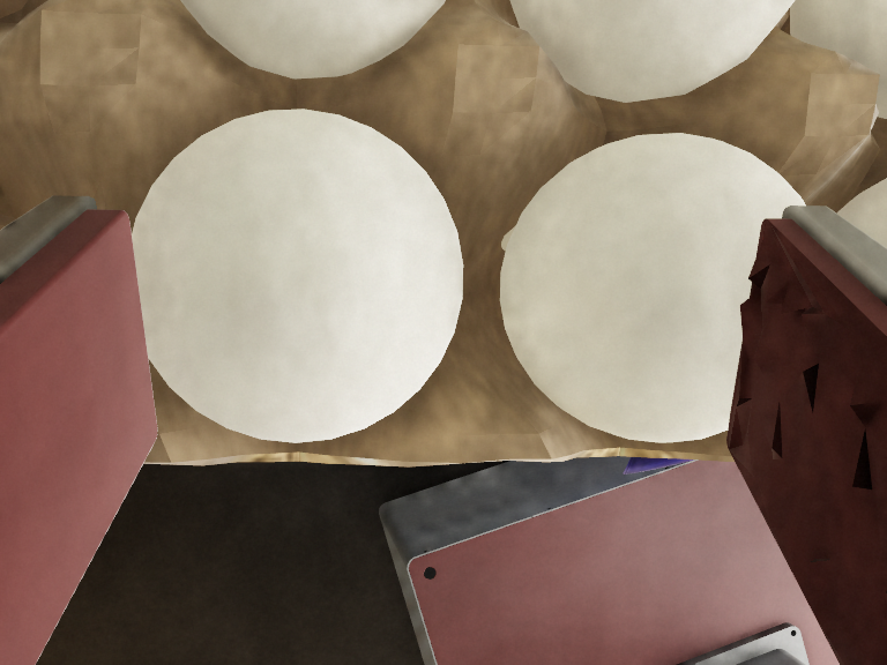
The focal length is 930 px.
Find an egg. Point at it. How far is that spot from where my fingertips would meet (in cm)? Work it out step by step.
Where the fingertips would meet: pixel (438, 331), depth ≈ 7.9 cm
Egg: pixel (265, 278), depth ≈ 9.6 cm
Forward = object depth - fingertip depth = 9.6 - 7.9 = 1.7 cm
Right of the fingertips ≈ -1.8 cm
Down from the fingertips ≈ -0.5 cm
Straight-line distance = √(forward² + right² + down²) = √(1.7² + (-1.8)² + (-0.5)²) = 2.5 cm
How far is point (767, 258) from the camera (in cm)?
7.2
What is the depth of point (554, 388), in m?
0.12
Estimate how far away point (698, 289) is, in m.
0.10
